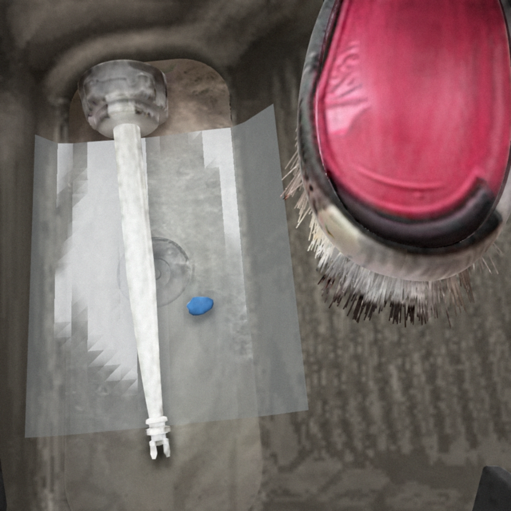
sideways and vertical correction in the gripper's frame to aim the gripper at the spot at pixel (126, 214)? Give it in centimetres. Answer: Left 12.0 cm, down 7.7 cm.
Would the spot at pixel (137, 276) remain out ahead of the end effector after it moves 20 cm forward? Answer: Yes.
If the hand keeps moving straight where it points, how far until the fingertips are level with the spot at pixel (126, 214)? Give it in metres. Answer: 0.400 m.
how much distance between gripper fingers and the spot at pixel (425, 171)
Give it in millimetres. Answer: 94 mm.
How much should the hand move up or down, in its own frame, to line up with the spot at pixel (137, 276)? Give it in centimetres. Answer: Down 12.2 cm.
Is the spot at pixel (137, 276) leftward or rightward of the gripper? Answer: Left.
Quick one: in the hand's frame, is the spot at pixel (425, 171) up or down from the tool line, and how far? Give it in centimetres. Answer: Up 4.4 cm.
